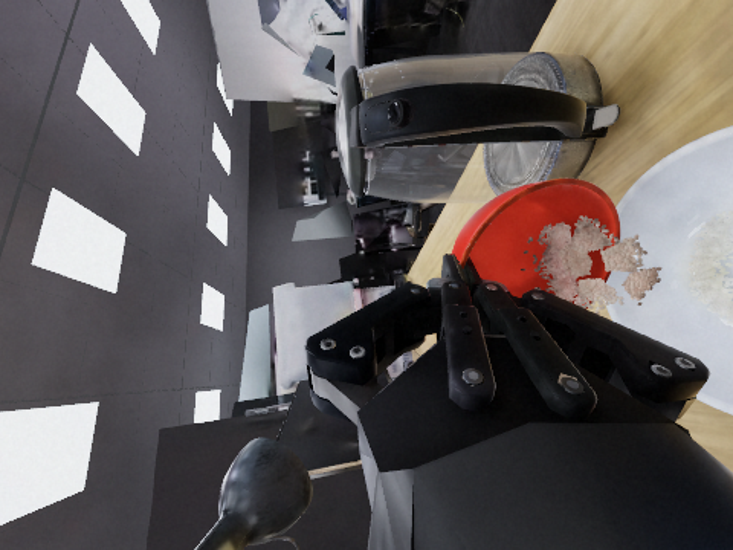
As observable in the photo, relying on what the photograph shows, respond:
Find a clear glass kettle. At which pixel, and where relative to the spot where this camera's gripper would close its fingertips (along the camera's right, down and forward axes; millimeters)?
(552,100), offset (74, -117, 18)

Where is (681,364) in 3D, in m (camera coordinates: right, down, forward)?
(0.096, 0.027, 0.079)

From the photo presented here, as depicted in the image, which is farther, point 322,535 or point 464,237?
point 322,535

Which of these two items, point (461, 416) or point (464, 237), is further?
point (464, 237)

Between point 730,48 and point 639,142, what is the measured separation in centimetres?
6.9

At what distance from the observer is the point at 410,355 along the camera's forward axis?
4.294 ft

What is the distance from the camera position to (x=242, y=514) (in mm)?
439

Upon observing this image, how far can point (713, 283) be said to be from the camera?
17.5 centimetres

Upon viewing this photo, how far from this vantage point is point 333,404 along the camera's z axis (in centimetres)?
9.4

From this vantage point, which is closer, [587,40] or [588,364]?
[588,364]

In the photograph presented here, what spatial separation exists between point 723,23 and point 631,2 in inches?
3.35

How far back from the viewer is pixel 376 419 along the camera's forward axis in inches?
2.89

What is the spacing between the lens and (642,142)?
0.724 feet

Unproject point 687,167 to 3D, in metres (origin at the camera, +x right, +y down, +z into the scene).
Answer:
(0.201, -0.067, 0.161)

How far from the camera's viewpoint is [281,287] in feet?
4.67

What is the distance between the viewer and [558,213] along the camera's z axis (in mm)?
181

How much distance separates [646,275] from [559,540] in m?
0.19

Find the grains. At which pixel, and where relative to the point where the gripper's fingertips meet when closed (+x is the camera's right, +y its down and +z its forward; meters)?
(579, 266), offset (0.083, -0.002, 0.004)

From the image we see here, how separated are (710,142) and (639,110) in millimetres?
108

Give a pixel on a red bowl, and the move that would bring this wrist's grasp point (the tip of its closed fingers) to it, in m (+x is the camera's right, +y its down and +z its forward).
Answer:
(548,203), offset (0.065, -0.043, 0.008)
